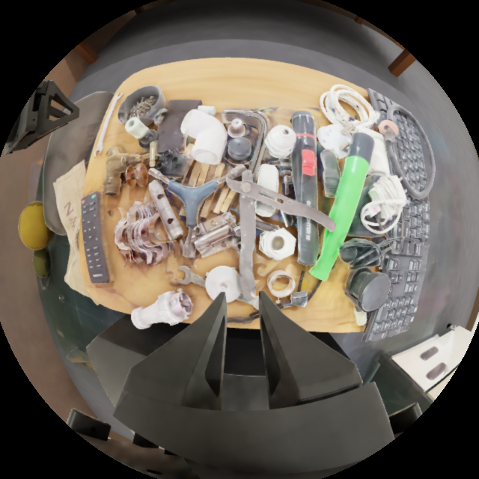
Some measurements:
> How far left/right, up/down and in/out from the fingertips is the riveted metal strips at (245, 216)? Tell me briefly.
Roughly 0.4 cm to the right, 2.6 cm up and 8.8 cm forward.
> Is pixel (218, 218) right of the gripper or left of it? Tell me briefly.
Left!
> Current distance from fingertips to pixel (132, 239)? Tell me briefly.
I'd put it at 16.3 cm.
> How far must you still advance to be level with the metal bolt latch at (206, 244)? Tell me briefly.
Approximately 8.7 cm.
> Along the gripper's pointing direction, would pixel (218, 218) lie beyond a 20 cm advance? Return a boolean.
false
